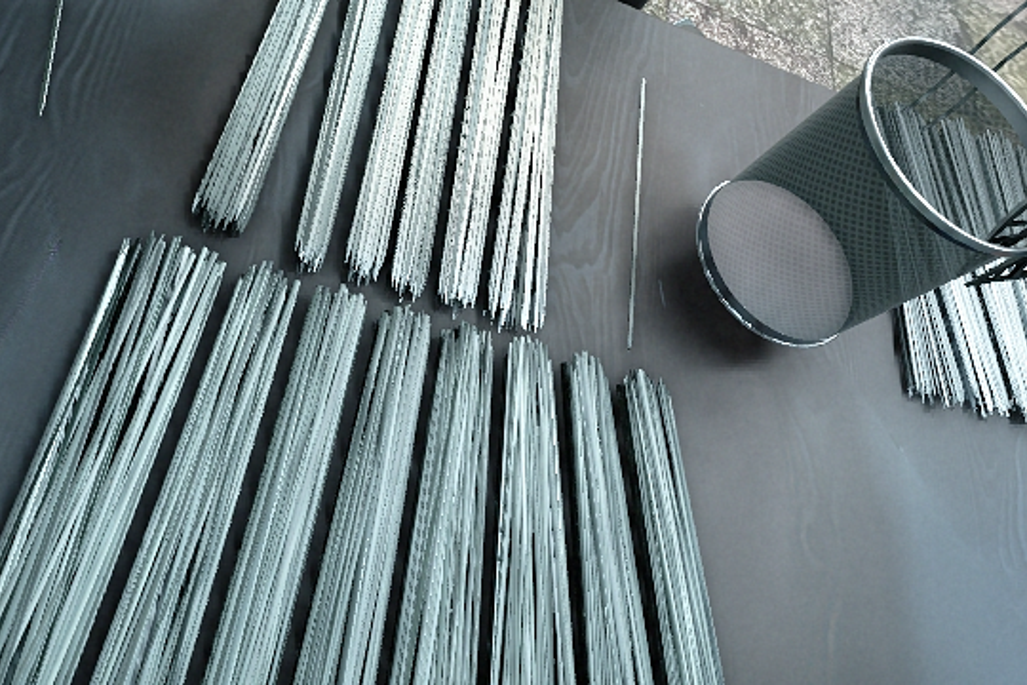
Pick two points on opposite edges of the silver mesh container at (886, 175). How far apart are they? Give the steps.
Physical size ≈ 14.2 cm
Edges: (846, 83), (935, 289)
Size in the image = √((935 - 846)² + (289 - 83)²) = 224 px
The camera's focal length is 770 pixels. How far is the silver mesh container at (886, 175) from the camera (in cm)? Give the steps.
Distance = focal length × physical size / size in the image = 770 × 14.2 / 224 = 48.8 cm
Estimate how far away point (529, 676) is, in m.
0.467
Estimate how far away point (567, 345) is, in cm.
58.0
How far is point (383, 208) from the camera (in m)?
0.550
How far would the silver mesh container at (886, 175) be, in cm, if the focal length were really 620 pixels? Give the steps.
Distance = focal length × physical size / size in the image = 620 × 14.2 / 224 = 39.3 cm
